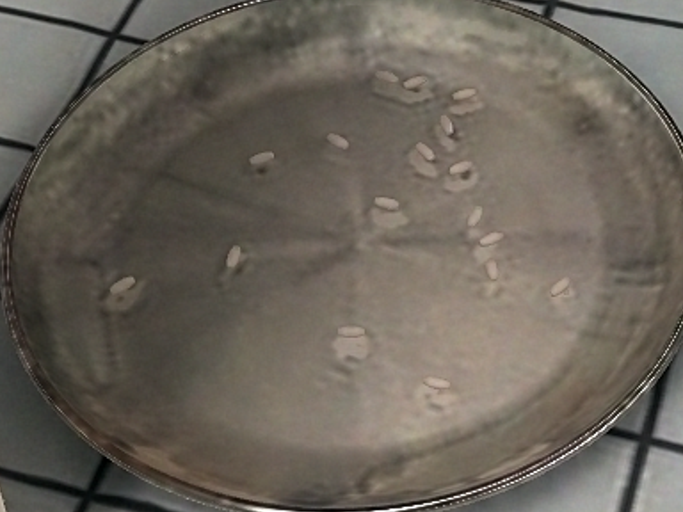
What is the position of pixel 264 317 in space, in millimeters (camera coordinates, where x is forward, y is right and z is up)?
(320, -15, -12)

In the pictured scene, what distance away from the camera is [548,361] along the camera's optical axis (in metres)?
0.308

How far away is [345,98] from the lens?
0.357m

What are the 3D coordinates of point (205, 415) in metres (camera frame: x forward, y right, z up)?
(0.306, -0.025, -0.030)

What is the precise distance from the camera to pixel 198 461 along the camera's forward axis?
11.64 inches

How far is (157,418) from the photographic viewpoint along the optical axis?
0.998ft

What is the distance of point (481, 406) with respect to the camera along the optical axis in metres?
0.302

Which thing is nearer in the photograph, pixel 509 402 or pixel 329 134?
pixel 509 402

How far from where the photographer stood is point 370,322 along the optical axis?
0.317m

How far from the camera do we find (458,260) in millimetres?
325

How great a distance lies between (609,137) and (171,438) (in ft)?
0.367

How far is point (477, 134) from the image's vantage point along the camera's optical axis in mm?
347

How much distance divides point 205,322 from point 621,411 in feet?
0.277

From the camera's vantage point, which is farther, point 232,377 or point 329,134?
point 329,134

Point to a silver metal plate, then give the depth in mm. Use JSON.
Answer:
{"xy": [570, 116], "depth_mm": 346}

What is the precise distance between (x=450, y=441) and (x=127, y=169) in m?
0.097

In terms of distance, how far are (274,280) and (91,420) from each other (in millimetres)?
50

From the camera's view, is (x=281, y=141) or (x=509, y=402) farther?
(x=281, y=141)
